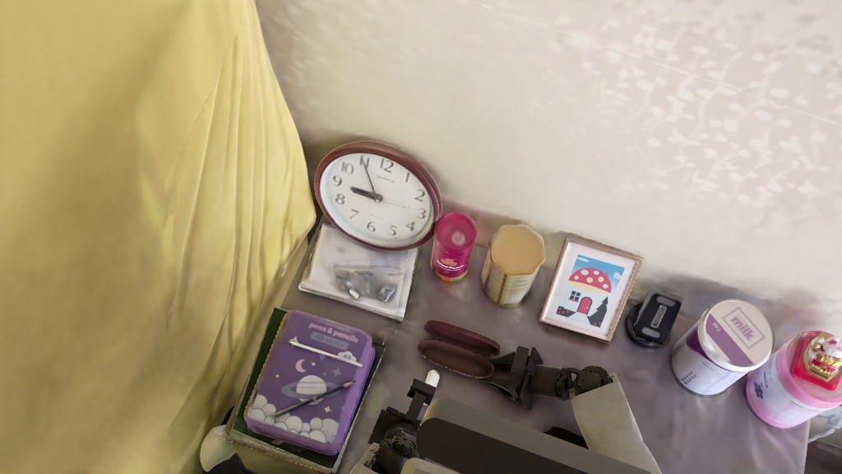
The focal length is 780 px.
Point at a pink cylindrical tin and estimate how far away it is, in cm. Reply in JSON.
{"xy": [454, 267], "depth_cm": 157.8}
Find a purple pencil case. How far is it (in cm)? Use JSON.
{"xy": [296, 369], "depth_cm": 144.7}
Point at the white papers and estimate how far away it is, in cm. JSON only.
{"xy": [335, 278], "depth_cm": 159.5}
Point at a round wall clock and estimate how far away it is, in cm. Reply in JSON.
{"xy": [361, 194], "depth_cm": 155.5}
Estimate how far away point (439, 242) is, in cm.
151.4
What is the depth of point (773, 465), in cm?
150.1
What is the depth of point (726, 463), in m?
1.498
